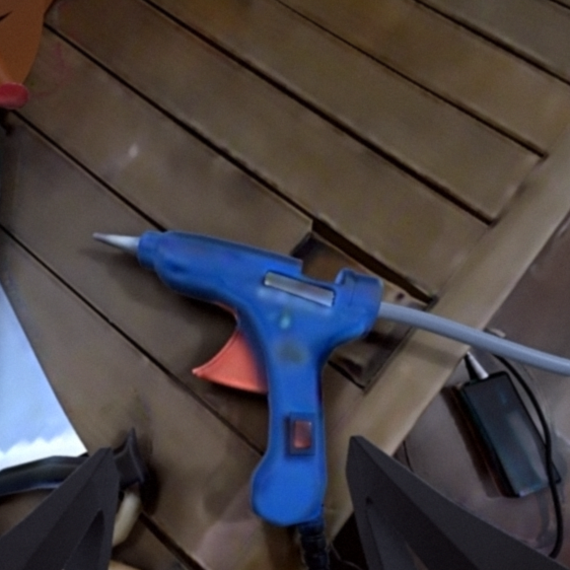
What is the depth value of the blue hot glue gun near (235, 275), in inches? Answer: It's roughly 6.5 in from the lens.
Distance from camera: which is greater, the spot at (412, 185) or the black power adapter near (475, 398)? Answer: The black power adapter near (475, 398) is more distant.
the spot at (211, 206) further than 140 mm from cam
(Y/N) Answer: Y
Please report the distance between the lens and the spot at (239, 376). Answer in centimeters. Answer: Looks like 16.3 cm.
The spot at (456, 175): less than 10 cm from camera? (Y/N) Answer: N
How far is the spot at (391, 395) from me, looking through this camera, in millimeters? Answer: Its depth is about 185 mm.
